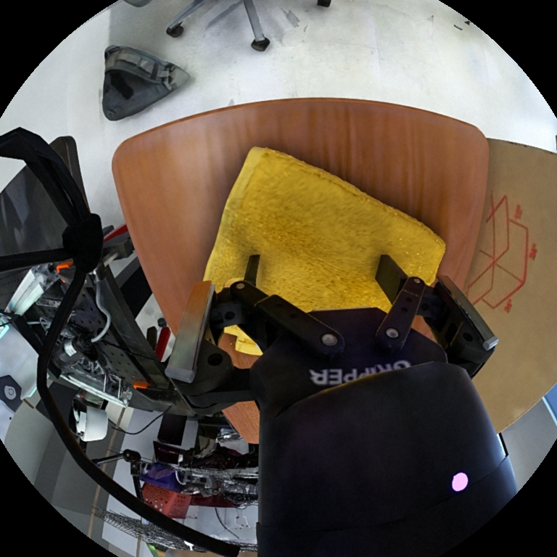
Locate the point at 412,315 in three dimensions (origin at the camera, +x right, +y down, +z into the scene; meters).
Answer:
(0.057, 0.016, 0.082)

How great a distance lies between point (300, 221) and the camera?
0.421 feet

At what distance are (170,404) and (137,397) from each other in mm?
187

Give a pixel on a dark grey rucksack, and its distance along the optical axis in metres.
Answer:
(135, 90), 0.480 metres

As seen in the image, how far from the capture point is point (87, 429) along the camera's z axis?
0.895 feet

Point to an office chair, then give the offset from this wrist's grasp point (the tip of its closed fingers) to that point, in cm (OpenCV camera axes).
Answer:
(260, 43), offset (-9.6, -81.6, 29.6)

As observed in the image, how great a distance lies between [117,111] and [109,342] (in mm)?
869

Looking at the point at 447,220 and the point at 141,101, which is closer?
the point at 447,220

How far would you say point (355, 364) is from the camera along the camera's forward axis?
0.234ft

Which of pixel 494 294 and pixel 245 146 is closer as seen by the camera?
pixel 245 146

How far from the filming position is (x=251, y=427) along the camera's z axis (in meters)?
0.363

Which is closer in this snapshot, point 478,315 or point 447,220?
point 478,315

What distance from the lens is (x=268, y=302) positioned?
94mm

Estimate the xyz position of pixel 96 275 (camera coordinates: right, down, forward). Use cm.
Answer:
(-20.5, -0.3, 19.1)

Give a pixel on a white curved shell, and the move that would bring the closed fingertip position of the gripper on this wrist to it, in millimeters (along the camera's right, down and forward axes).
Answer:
(92,423), offset (-446, 342, 122)

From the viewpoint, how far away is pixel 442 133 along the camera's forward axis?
0.114 m

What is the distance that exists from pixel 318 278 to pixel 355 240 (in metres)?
0.041

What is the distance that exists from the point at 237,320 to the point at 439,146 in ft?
0.645

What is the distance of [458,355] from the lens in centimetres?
7.1

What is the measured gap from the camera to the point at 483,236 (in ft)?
0.559
